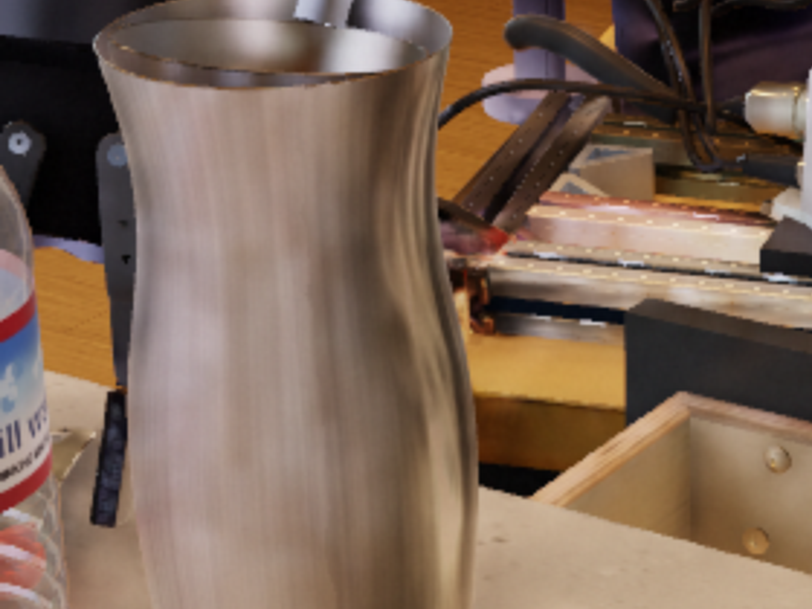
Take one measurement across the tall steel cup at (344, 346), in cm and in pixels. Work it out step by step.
Physical span ≈ 7.8 cm
Endpoints: (127, 361), (463, 339)
Span in the image = √((463 − 127)² + (361 − 339)²) = 337 px
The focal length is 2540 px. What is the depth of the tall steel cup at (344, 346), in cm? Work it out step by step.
Distance = focal length × physical span / span in the image = 2540 × 7.8 / 337 = 58.8 cm
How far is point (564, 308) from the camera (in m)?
1.245
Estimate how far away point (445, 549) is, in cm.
61.4
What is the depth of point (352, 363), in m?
0.578
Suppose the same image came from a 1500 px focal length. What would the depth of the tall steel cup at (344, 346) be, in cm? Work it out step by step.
Distance = focal length × physical span / span in the image = 1500 × 7.8 / 337 = 34.7 cm
